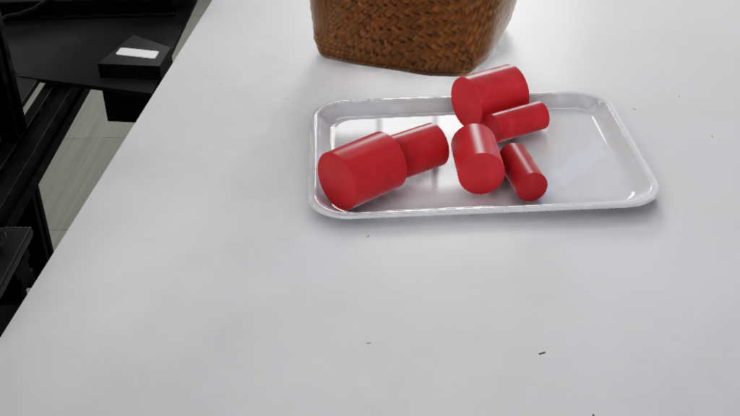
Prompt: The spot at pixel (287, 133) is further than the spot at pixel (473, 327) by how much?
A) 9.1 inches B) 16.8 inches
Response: A

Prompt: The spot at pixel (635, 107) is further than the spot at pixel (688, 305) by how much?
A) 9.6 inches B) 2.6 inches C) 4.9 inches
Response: A

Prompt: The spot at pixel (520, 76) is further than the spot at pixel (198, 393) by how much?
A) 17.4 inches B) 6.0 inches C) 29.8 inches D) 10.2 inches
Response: D

